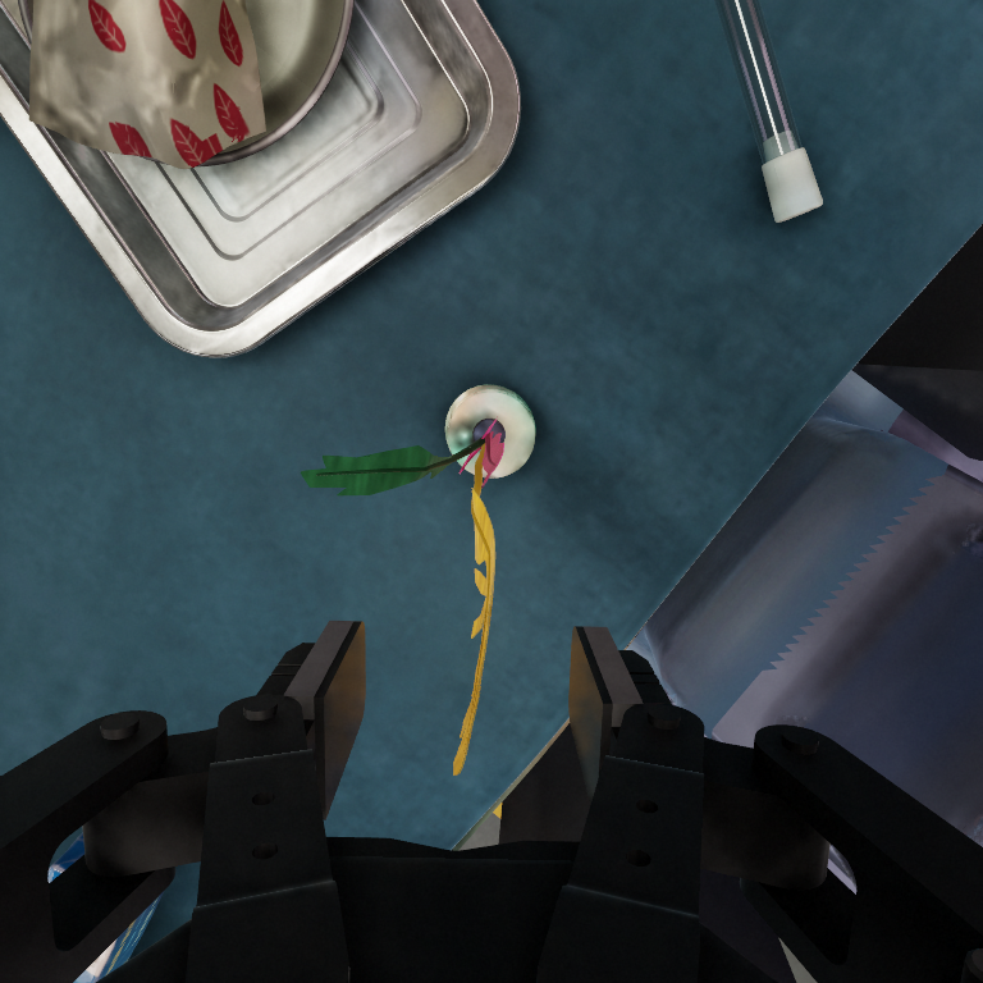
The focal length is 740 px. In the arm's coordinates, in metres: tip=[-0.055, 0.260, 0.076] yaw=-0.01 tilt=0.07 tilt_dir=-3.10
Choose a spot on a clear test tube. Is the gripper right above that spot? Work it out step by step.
Clear test tube: at (763, 59)
Spot straight below the gripper: (485, 595)
Offset right in the picture ~ 0.091 m
Offset up in the picture ~ 0.176 m
Picture right, in the arm's axes = (cos(yaw), sin(yaw)) = (cos(-0.01), sin(-0.01)) = (1.000, -0.010)
Picture up, in the arm's axes = (-sin(yaw), cos(yaw)) = (0.010, 1.000)
Move = offset right * picture right + offset up * picture up = 0.091 * (1.000, -0.010) + 0.176 * (0.010, 1.000) = (0.093, 0.175) m
New position = tip + move = (-0.055, 0.260) + (0.093, 0.175) = (0.038, 0.435) m
Length of the move = sqrt(0.093**2 + 0.175**2) = 0.198 m
Lined up (within 0.02 m)? 0.198 >= 0.02, so no
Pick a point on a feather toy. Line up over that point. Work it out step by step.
Feather toy: at (493, 420)
Spot straight below the gripper: (485, 595)
Offset right in the picture ~ -0.006 m
Offset up in the picture ~ 0.036 m
Picture right, in the arm's axes = (cos(yaw), sin(yaw)) = (cos(-0.01), sin(-0.01)) = (1.000, -0.010)
Picture up, in the arm's axes = (-sin(yaw), cos(yaw)) = (0.010, 1.000)
Move = offset right * picture right + offset up * picture up = -0.006 * (1.000, -0.010) + 0.036 * (0.010, 1.000) = (-0.006, 0.036) m
New position = tip + move = (-0.055, 0.260) + (-0.006, 0.036) = (-0.061, 0.296) m
Length of the move = sqrt((-0.006)**2 + 0.036**2) = 0.036 m
Lined up to begin with (within 0.02 m)? 0.036 >= 0.02, so no
